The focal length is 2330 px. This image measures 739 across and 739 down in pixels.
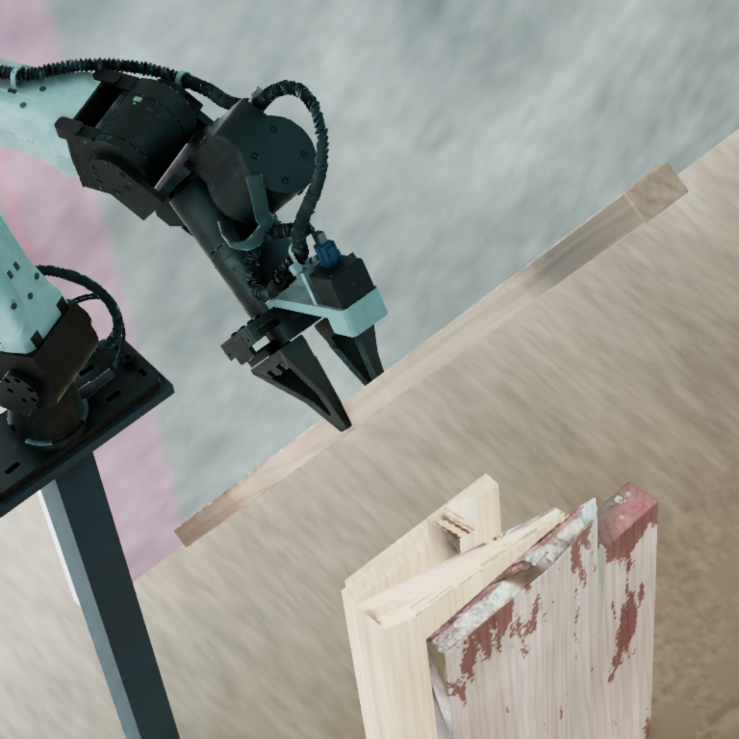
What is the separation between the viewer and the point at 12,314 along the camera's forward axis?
1.875m

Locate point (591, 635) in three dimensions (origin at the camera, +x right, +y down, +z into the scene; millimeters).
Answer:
(233, 280, 2447)

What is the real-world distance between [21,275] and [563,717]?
0.922 metres

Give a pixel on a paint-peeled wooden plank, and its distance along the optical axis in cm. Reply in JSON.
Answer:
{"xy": [546, 611], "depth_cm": 230.8}

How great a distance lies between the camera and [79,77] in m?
1.643

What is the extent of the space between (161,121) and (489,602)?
0.783 m

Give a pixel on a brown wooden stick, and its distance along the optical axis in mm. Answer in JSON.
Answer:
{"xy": [424, 358], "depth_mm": 1493}

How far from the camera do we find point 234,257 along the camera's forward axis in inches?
63.94

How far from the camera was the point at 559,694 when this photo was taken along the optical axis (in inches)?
96.97

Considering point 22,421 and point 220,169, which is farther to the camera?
point 22,421

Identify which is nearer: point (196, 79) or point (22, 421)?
point (196, 79)

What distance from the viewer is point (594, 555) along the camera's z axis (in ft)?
7.646

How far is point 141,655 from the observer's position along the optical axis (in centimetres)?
234.1

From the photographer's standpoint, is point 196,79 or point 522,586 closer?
point 196,79

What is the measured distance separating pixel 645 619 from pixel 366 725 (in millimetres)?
324

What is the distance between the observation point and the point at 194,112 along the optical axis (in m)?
1.641

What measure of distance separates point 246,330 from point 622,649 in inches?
41.27

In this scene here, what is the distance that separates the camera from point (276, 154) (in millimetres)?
1565

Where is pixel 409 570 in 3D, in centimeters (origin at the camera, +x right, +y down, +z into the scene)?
(4.0, 20.0, 231.8)
